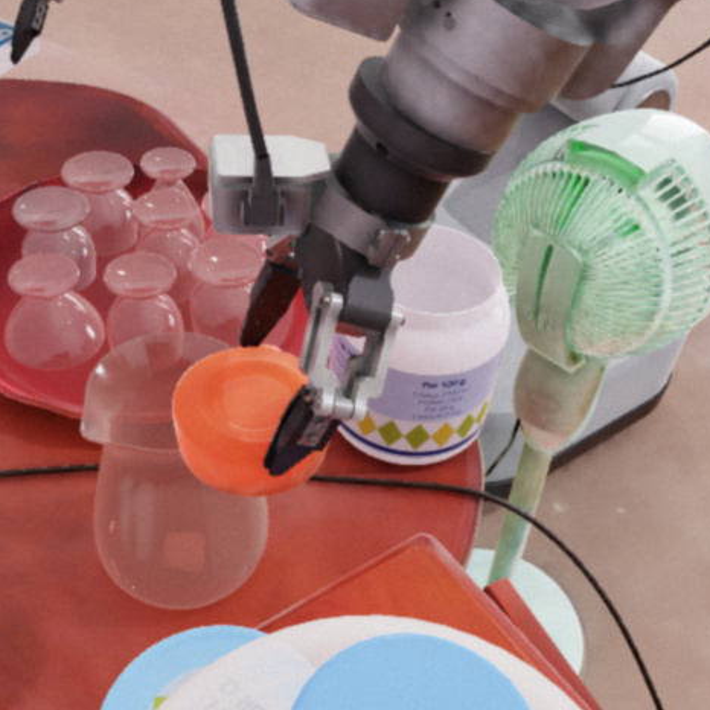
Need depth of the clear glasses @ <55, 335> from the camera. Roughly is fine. 33 inches
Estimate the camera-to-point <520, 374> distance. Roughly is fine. 44 inches
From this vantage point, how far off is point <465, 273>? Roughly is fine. 32 inches
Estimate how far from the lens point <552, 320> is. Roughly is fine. 39 inches
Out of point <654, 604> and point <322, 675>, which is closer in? point <322, 675>
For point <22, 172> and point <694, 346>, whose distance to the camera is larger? point <694, 346>
